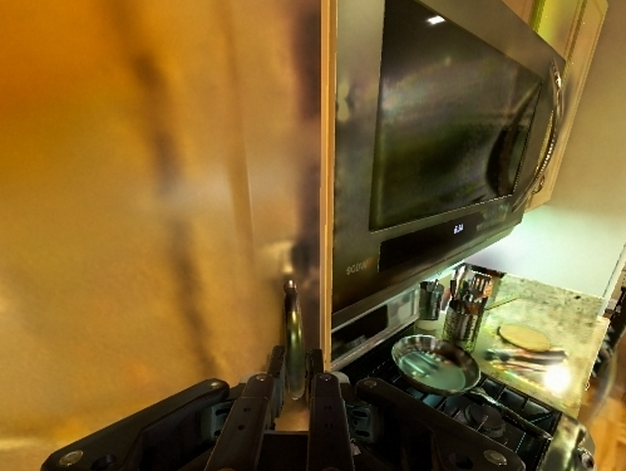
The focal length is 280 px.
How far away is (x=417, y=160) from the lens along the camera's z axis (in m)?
0.39

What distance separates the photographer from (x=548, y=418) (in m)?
0.76

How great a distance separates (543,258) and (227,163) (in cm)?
175.5

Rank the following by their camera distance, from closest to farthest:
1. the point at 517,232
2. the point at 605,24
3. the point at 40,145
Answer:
1. the point at 40,145
2. the point at 605,24
3. the point at 517,232

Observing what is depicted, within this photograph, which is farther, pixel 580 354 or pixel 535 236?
pixel 535 236

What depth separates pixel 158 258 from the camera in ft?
0.48

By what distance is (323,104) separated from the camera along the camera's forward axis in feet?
0.46

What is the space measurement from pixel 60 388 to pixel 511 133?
757mm

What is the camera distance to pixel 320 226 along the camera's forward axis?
154mm

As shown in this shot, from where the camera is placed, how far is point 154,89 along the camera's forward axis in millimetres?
129

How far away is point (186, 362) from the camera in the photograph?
0.16 metres

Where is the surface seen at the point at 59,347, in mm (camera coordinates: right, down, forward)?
(-144, 65, 149)

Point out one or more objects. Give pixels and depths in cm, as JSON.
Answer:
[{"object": "silver frying pan", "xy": [417, 367], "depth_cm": 92.1}, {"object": "trivet", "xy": [522, 342], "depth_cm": 107.9}]

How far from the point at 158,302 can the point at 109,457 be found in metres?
0.09

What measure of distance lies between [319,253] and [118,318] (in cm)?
11.8

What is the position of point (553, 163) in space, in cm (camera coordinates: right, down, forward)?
(98.6, -27.6, 122.1)

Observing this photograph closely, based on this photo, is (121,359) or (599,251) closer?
(121,359)

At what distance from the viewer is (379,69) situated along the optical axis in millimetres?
301
